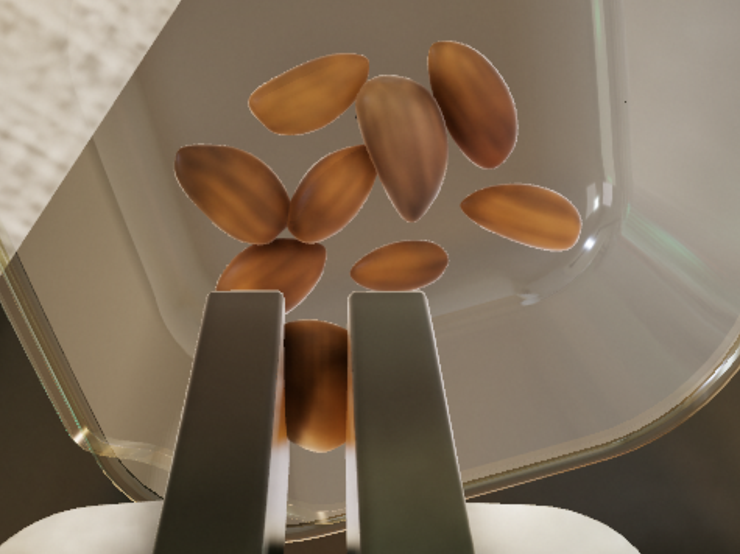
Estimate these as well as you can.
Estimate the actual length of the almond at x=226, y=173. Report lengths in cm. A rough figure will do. 2
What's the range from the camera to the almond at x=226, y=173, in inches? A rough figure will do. 5
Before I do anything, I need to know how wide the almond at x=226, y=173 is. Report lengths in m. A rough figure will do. 0.01
